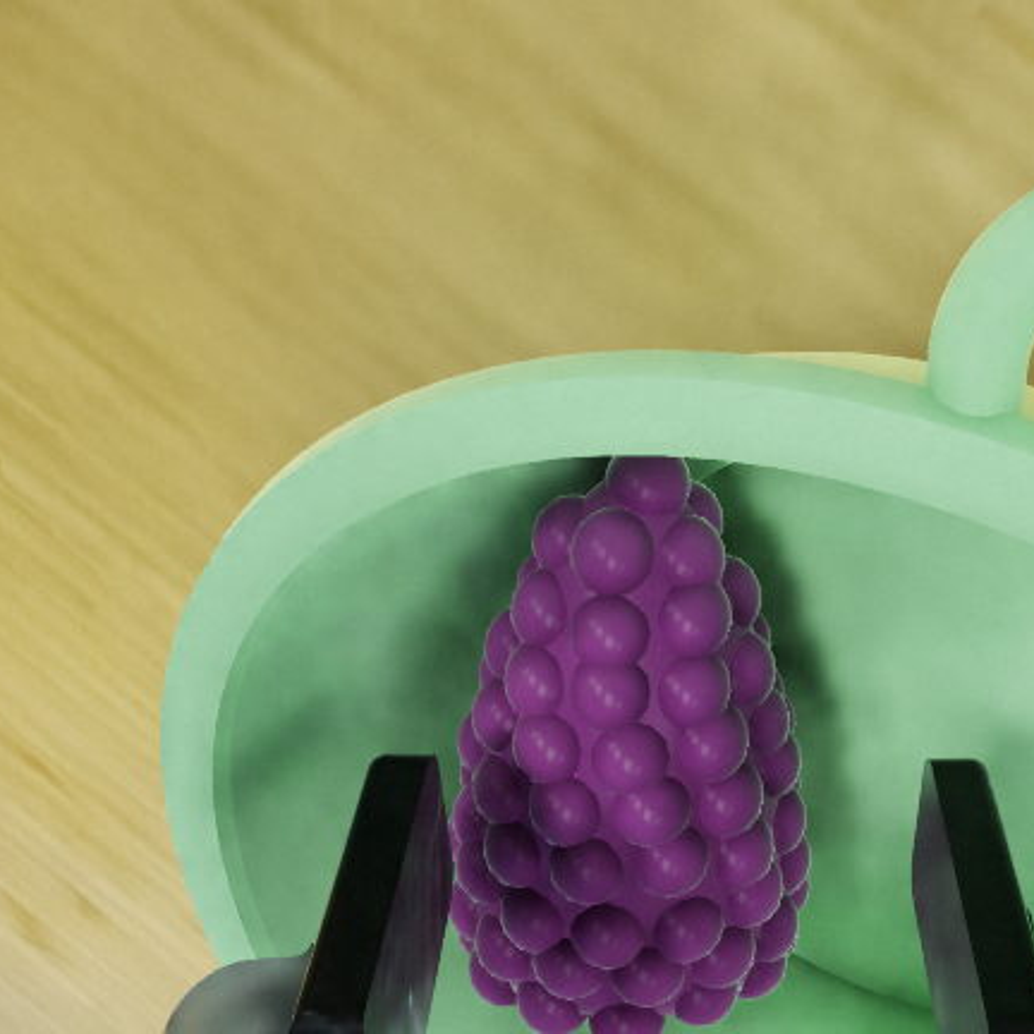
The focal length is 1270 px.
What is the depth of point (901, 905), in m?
0.19
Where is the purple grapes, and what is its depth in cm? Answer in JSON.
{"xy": [613, 676], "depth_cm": 14.6}
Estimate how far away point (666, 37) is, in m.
0.14
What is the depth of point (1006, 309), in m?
0.08
